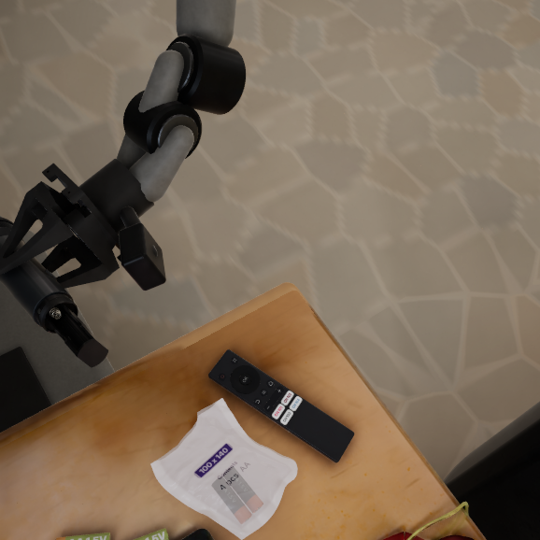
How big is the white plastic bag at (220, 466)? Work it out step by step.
Real span: about 12.1 cm
Opposite edges: (184, 435), (273, 513)
Apparent span = sqrt((273 - 184)^2 + (513 - 435)^2) = 118 px
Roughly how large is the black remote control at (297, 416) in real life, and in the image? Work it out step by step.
Real span: about 17.2 cm
Opposite edges: (216, 362), (346, 449)
Apparent span = sqrt((346 - 216)^2 + (449 - 362)^2) = 156 px
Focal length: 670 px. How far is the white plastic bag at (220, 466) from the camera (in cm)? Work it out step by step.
Depth = focal length * real span / apparent span = 670 * 12.1 / 118 = 68.7 cm
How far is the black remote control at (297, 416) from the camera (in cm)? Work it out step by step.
Depth = focal length * real span / apparent span = 670 * 17.2 / 156 = 73.9 cm
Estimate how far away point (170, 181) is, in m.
0.621
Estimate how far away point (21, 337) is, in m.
1.363
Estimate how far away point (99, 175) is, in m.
0.610
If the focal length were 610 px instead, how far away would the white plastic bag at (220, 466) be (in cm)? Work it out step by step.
Depth = focal length * real span / apparent span = 610 * 12.1 / 118 = 62.6 cm
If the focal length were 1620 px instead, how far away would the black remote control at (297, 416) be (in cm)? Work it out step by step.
Depth = focal length * real span / apparent span = 1620 * 17.2 / 156 = 178.6 cm
